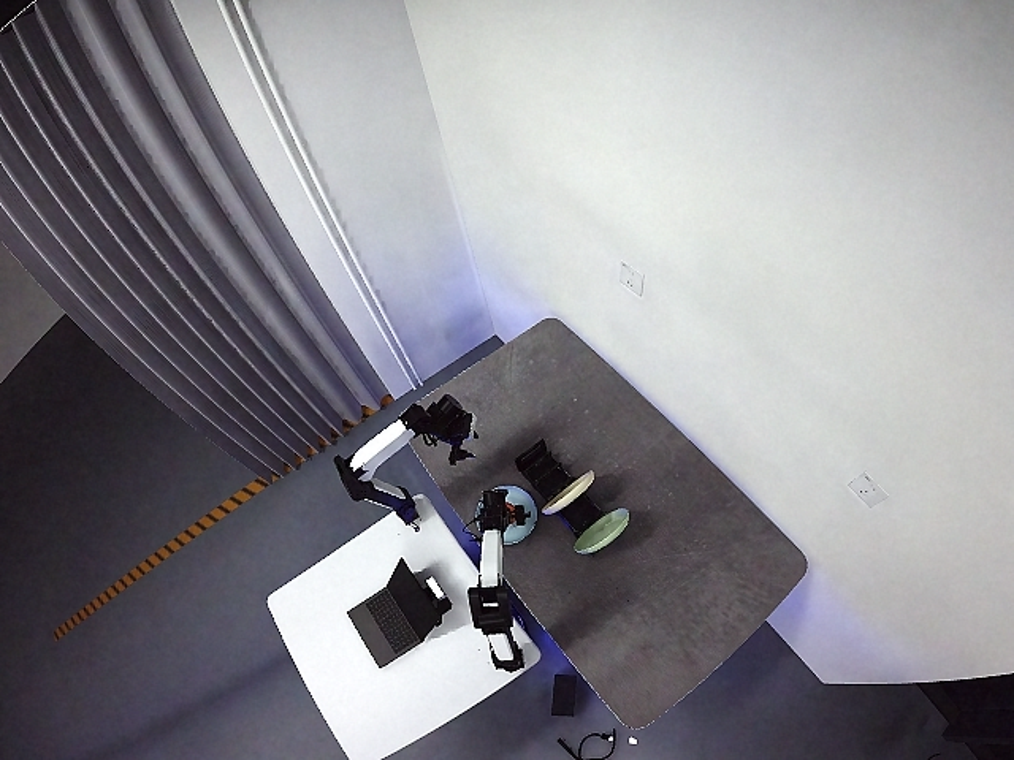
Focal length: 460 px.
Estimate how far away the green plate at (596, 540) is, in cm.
135.8
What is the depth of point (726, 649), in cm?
108.4
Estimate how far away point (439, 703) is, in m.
1.125
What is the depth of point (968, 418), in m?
0.510
